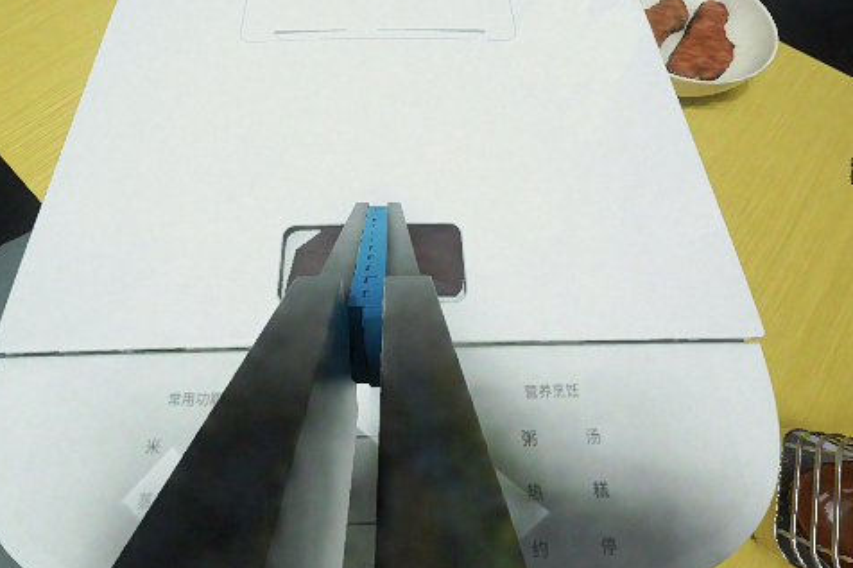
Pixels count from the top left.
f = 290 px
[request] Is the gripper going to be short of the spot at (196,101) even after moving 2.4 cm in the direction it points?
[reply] Yes.
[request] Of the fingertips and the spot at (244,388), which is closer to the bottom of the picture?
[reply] The spot at (244,388).
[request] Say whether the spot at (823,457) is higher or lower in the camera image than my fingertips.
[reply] Lower.
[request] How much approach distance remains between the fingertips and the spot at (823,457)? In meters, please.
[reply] About 0.043 m.
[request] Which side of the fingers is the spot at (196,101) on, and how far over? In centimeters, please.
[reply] 6.9 cm to the left.
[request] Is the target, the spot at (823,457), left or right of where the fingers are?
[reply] Right.
